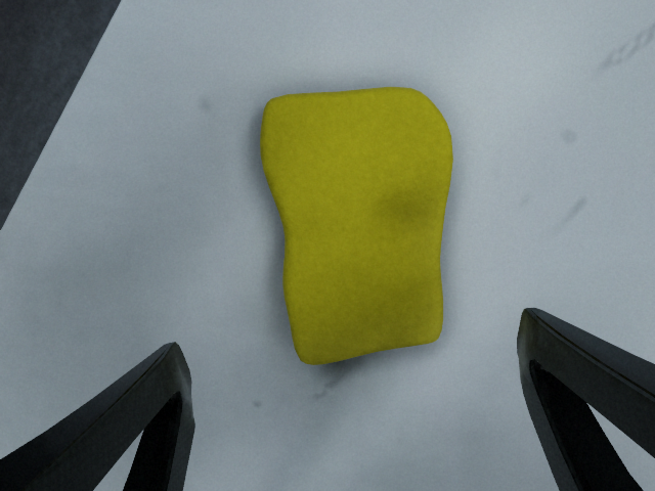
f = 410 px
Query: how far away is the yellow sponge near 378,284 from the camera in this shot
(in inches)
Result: The depth is 5.6 in.
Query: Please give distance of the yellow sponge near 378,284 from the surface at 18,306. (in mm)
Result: roughly 147 mm
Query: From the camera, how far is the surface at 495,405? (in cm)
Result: About 18.0 cm from the camera.
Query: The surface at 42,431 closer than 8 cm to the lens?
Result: No
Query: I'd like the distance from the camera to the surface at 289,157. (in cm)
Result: The depth is 13.0 cm.
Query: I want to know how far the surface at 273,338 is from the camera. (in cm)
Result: Depth: 17.1 cm.
